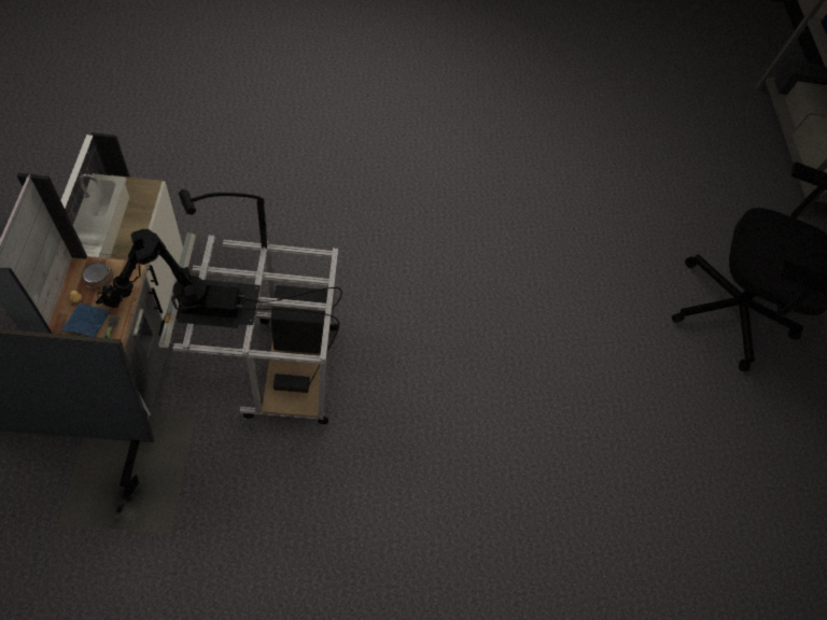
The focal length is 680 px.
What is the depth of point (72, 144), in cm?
335.3
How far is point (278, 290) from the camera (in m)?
2.67
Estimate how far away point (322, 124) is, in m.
3.64
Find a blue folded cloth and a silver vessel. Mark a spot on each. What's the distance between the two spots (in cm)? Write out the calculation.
Blue folded cloth: at (90, 319), depth: about 222.5 cm
Silver vessel: at (96, 278), depth: about 227.5 cm
Gap across the image: about 13.7 cm
Depth gap = 227.5 - 222.5 = 5.0 cm
Distance = sqrt(gap across the image^2 + depth gap^2) = sqrt(13.7^2 + 5.0^2) = 14.6 cm
